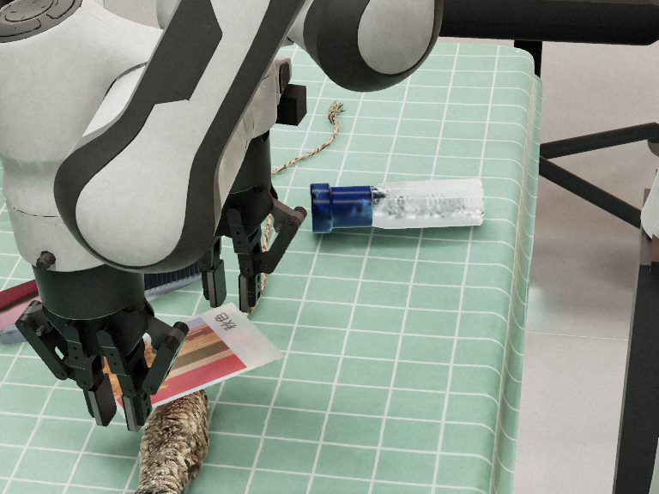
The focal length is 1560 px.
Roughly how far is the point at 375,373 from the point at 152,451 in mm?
221

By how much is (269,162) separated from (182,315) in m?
0.226

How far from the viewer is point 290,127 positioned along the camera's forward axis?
1.696 m

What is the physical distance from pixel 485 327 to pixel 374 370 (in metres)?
0.115

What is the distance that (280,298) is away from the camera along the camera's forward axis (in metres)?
1.430

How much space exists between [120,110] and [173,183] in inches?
2.55

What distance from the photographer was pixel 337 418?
128.5 cm

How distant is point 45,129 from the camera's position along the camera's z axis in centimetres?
98.9

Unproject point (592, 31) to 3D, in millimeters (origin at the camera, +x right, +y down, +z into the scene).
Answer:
(424, -348, 2517)

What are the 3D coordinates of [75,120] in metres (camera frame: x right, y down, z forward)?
(-0.161, -0.080, 0.992)

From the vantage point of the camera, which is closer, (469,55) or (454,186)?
(454,186)

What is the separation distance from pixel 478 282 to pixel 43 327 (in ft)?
1.495

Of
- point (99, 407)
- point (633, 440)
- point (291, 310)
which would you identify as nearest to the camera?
point (99, 407)

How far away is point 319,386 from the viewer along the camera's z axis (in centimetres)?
132.1

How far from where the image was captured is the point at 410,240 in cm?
150.6

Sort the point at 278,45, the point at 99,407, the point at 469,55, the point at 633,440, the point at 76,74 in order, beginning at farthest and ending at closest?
the point at 469,55
the point at 633,440
the point at 99,407
the point at 76,74
the point at 278,45

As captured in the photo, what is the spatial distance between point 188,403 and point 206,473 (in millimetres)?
57

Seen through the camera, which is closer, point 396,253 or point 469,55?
point 396,253

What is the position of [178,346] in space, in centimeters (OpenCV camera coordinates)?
(-10.8, 7.0, 111.1)

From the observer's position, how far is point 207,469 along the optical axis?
48.62 inches

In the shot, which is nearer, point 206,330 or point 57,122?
point 57,122

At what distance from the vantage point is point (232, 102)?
87.5 cm

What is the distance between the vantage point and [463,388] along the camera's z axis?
1.314 metres
